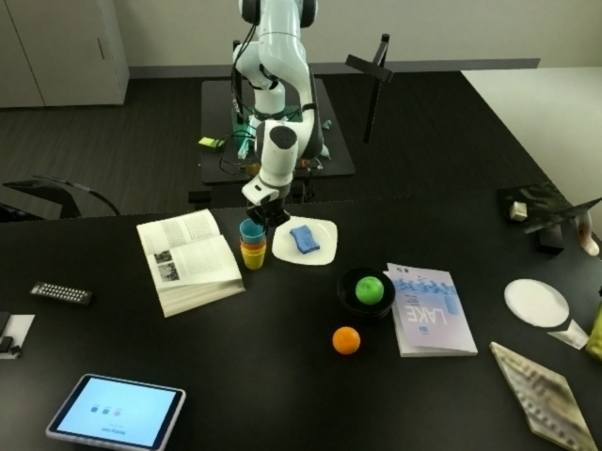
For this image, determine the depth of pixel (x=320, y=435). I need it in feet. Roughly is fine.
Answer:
4
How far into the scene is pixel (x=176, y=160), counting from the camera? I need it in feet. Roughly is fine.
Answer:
10
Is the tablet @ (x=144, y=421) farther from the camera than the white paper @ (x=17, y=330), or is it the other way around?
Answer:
white paper
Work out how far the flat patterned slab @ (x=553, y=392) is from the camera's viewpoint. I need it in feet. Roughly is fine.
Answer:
4
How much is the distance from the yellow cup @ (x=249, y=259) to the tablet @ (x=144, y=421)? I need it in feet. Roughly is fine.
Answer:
2
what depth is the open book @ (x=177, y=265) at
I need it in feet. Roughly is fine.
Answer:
4
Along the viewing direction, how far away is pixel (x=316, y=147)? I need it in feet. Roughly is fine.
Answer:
4
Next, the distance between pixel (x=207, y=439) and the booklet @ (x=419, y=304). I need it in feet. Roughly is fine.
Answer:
2
